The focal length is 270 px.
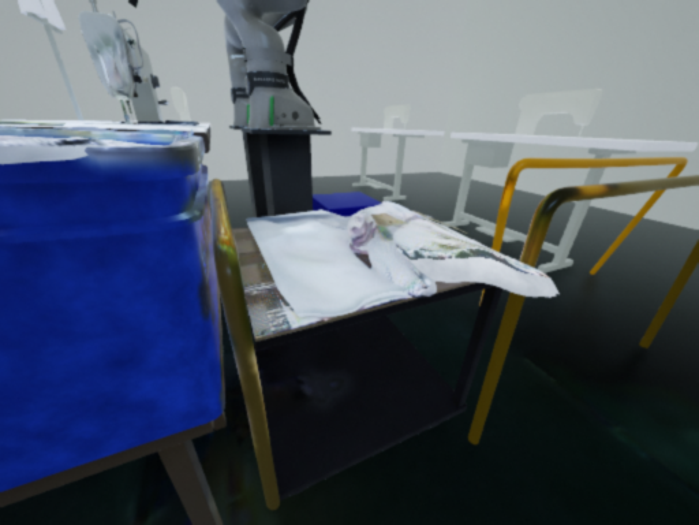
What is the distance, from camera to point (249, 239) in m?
0.651

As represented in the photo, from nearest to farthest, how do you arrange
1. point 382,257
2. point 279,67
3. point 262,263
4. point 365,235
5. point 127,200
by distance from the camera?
point 127,200, point 382,257, point 262,263, point 365,235, point 279,67

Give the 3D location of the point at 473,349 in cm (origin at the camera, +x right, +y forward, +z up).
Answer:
(29.1, 64.1, -20.4)

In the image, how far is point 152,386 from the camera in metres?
0.264

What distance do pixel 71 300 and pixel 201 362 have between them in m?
0.119

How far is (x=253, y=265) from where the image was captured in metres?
0.533

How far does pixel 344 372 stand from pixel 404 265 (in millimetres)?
473

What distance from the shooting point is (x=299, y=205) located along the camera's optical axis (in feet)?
3.100

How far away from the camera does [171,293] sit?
23.0 cm

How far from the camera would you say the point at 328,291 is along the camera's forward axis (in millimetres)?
442

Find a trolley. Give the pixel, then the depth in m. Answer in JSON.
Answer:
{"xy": [306, 416], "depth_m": 0.687}

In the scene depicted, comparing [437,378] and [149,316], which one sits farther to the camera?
[437,378]

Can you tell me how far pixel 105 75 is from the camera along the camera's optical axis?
0.746 m

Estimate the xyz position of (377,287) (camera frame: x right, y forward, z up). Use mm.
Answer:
(47, 457, -42)

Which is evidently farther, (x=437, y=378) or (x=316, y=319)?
(x=437, y=378)

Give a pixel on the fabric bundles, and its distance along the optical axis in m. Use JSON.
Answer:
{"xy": [447, 246], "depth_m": 0.454}

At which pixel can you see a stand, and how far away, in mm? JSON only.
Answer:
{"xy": [198, 488], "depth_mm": 400}

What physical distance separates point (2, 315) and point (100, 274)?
64 mm

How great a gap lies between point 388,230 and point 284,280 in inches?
9.50

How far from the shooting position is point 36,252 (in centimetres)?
18.1

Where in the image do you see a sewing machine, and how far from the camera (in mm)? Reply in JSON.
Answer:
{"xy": [126, 70], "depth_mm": 760}
